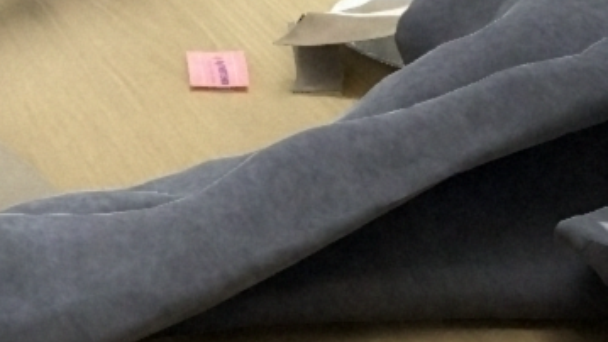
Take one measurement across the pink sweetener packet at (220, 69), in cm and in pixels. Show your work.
True size ≈ 3.5 cm
Opposite edges: (187, 69), (247, 69)
Size in the image = 247 - 187 = 60 px
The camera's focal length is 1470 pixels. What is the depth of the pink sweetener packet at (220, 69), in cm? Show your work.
Distance = focal length × true size / size in the image = 1470 × 3.5 / 60 = 85.8 cm
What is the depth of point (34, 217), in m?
0.550
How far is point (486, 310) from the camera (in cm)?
58.9
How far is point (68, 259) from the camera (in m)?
0.534
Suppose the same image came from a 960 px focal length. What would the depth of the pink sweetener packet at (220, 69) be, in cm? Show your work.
Distance = focal length × true size / size in the image = 960 × 3.5 / 60 = 56.0 cm
